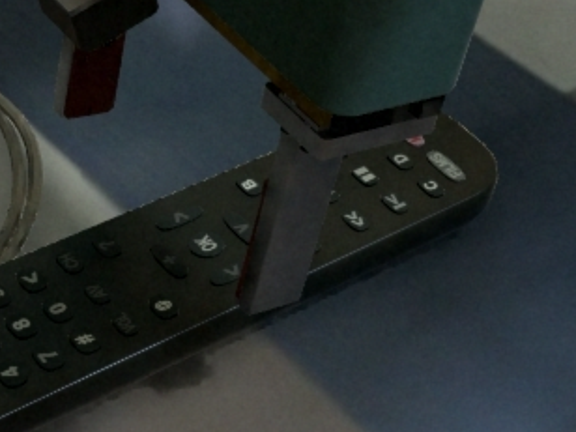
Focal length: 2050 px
The distance between the lens and pixel 70,75 is 597 mm.
The distance between the lens and pixel 94,259 is 597 mm.
The distance between the lens and pixel 423,27 is 479 mm.
